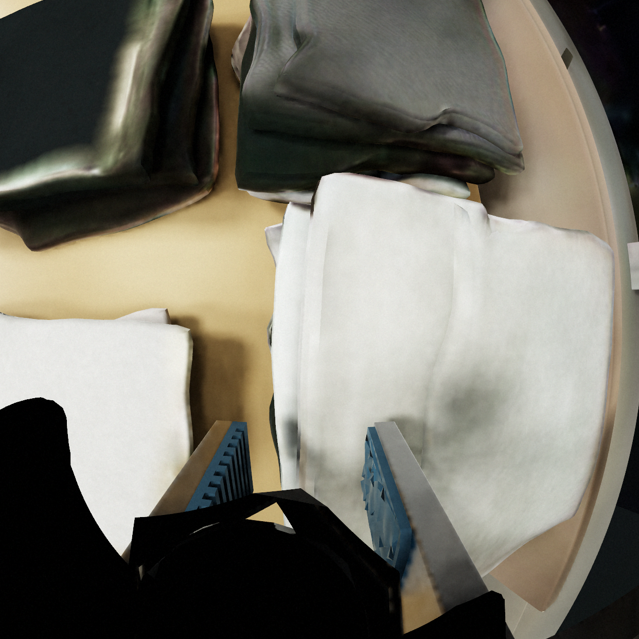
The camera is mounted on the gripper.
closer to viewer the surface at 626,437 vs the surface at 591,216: surface at 591,216
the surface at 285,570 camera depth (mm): 14
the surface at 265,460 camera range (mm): 204
